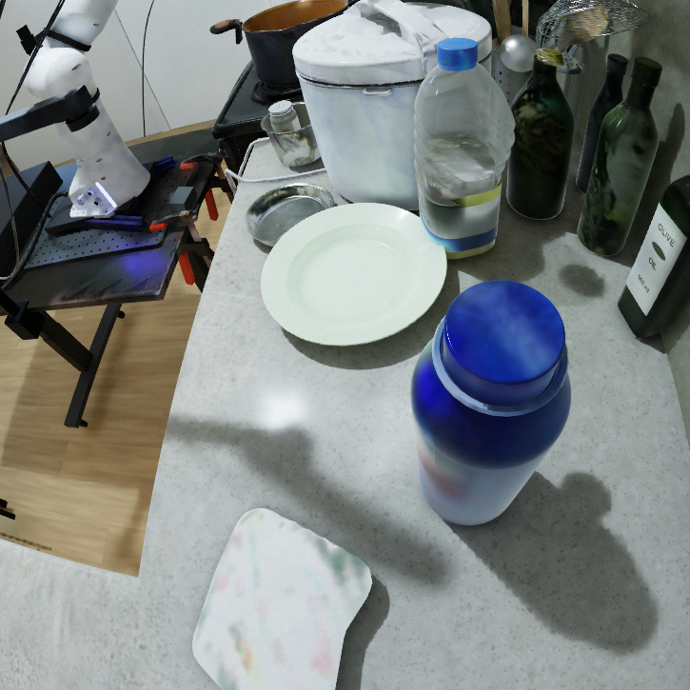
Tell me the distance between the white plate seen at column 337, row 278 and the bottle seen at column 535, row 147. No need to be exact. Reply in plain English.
They're about 12 in apart.
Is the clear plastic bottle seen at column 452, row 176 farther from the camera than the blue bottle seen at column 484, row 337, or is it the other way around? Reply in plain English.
The clear plastic bottle is further.
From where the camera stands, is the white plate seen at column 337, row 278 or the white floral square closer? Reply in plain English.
The white floral square is closer.
